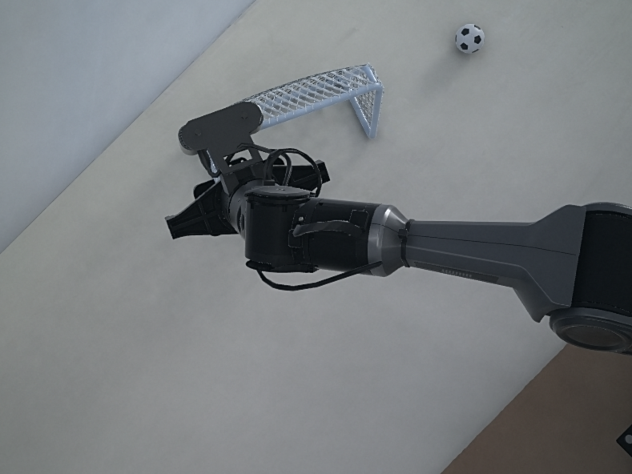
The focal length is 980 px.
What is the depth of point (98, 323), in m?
1.061
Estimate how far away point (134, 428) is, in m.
1.017
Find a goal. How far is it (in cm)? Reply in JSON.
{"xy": [351, 93], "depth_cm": 103.1}
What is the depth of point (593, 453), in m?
1.000
